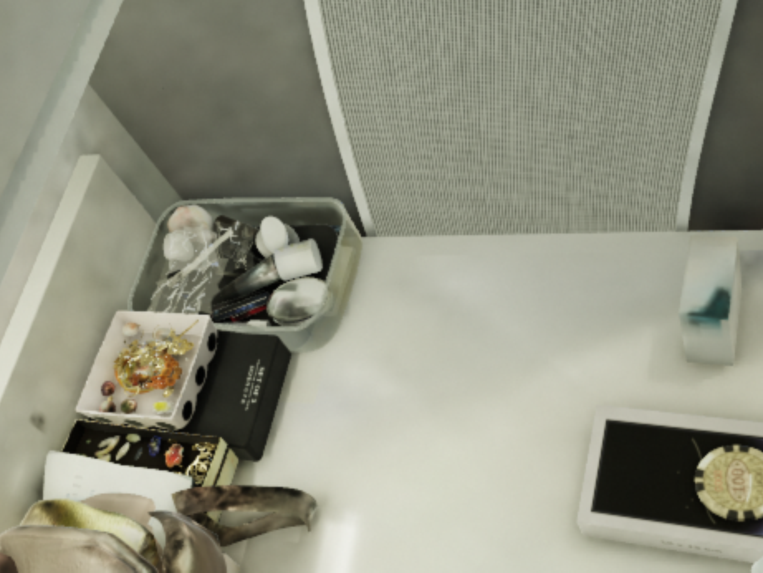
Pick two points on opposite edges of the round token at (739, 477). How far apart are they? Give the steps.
True size ≈ 5.6 cm
Opposite edges: (739, 445), (739, 521)
Size in pixels = 521 − 445 = 76 px
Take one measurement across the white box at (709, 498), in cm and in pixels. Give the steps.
True size ≈ 10.1 cm
Opposite edges: (703, 554), (718, 417)
Size in pixels = √((718 − 703)² + (554 − 417)²) = 138 px
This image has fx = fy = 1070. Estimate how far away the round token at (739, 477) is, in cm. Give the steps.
Depth = focal length × true size ÷ size in pixels = 1070 × 5.6 ÷ 76 = 78.8 cm
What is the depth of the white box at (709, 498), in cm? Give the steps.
Depth = focal length × true size ÷ size in pixels = 1070 × 10.1 ÷ 138 = 78.3 cm
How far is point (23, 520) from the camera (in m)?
0.913
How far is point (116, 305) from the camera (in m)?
1.061
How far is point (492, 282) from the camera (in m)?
0.984
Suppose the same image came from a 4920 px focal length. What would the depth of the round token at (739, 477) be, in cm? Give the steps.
Depth = focal length × true size ÷ size in pixels = 4920 × 5.6 ÷ 76 = 362.5 cm
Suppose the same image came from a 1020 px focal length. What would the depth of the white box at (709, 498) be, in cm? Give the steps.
Depth = focal length × true size ÷ size in pixels = 1020 × 10.1 ÷ 138 = 74.7 cm
